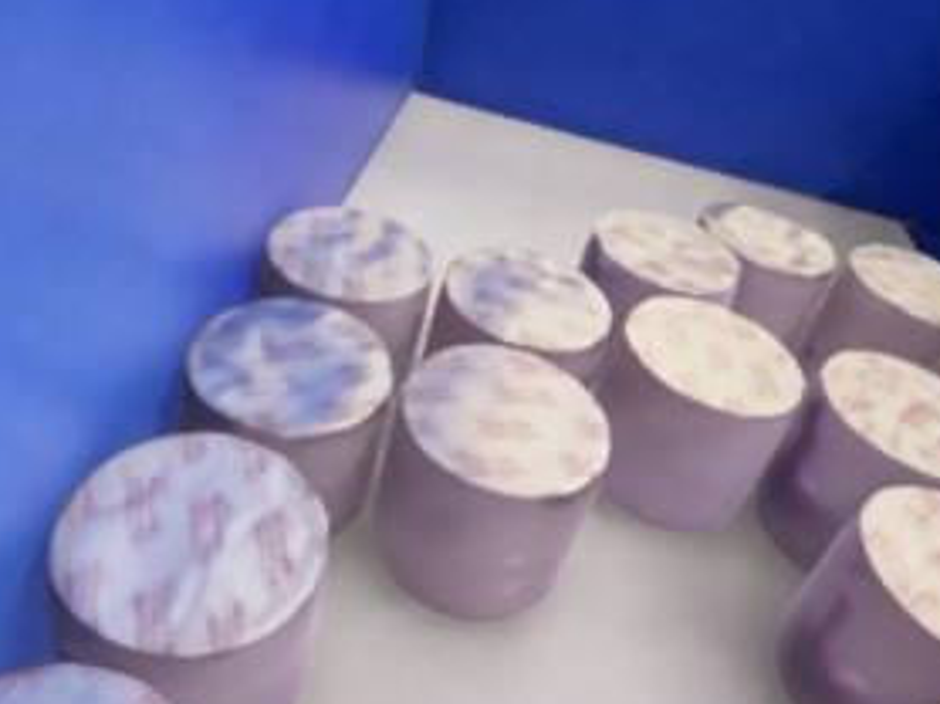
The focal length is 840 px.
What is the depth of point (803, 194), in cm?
56.5
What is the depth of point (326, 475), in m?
0.240
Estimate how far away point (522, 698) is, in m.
0.234
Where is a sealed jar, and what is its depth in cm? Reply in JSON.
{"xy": [705, 455], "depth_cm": 27.1}
